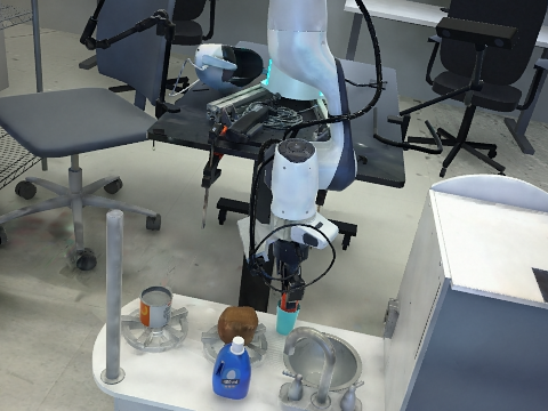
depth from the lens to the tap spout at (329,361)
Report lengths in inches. 38.7 in
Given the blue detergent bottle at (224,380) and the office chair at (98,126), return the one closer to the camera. the blue detergent bottle
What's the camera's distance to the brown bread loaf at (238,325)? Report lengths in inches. 43.1 in
